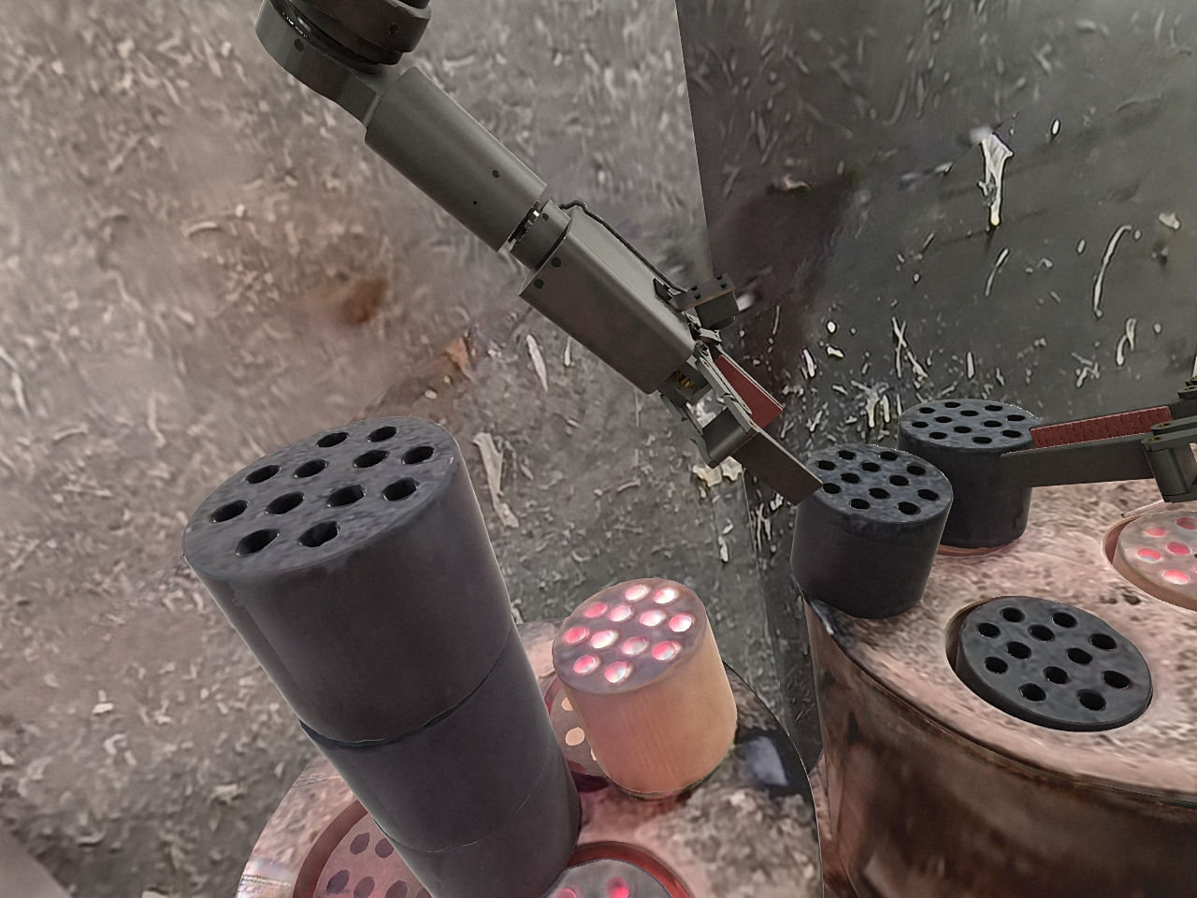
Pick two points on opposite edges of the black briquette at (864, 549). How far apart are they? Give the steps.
Actual span: about 13.3 cm
Edge pixels: (850, 616), (886, 447)
Span in pixels = sqrt((886 - 850)^2 + (616 - 447)^2) = 173 px
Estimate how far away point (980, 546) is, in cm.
46.6
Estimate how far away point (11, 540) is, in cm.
49.3
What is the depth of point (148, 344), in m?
0.473
